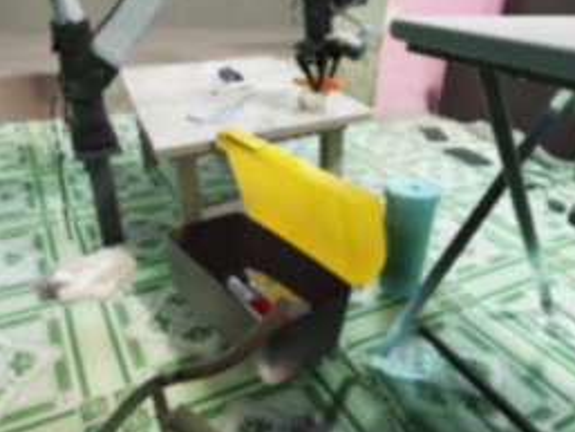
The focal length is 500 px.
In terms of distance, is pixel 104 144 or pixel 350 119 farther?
pixel 350 119

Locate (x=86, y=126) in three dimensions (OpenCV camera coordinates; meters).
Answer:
(-0.366, -0.162, 0.896)

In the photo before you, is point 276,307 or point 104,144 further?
point 104,144

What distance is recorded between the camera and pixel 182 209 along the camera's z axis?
3.282ft

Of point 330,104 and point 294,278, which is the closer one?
point 294,278

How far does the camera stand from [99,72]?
85.5cm

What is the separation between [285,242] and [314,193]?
19.4cm

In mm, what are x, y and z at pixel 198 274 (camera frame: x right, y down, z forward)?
(-140, 90, 795)

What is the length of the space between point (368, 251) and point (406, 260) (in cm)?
19.3

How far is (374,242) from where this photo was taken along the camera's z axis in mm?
726

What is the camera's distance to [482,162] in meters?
1.57

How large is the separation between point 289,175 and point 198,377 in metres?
0.30

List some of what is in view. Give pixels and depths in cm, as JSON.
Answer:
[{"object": "yellow toolbox", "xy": [314, 222], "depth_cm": 75.1}]

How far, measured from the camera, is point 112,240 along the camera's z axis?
40.70 inches

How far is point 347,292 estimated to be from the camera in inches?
29.52

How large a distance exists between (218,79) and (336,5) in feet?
1.24

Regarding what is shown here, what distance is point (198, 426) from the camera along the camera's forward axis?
53.6 centimetres

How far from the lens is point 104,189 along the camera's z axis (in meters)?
0.97
